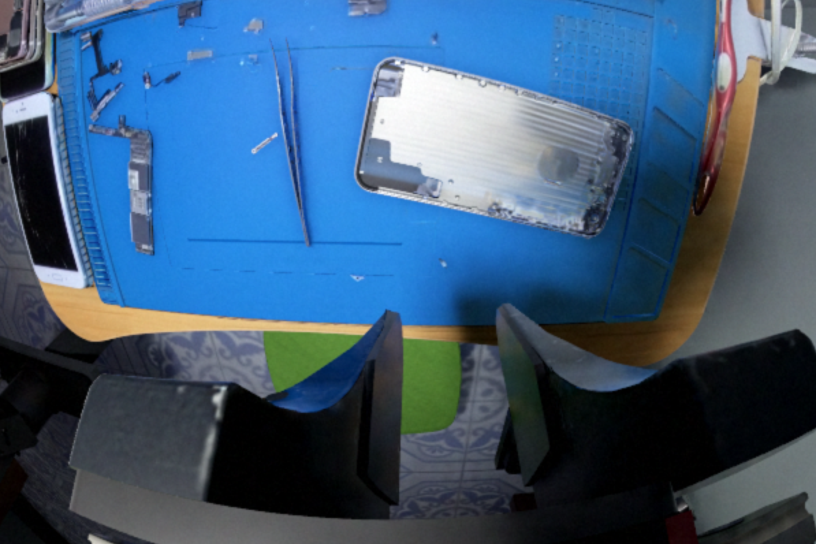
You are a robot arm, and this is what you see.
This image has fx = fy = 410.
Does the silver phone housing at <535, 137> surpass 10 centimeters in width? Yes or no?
No
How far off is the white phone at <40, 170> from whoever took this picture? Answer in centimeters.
19.6 centimeters
